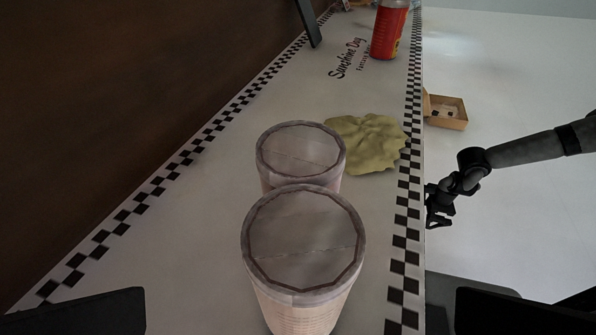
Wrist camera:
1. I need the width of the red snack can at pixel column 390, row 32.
Approximately 63 millimeters.
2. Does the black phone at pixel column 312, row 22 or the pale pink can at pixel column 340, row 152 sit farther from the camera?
The black phone sits farther back.
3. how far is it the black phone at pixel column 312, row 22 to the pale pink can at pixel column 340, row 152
Close to 574 millimeters.
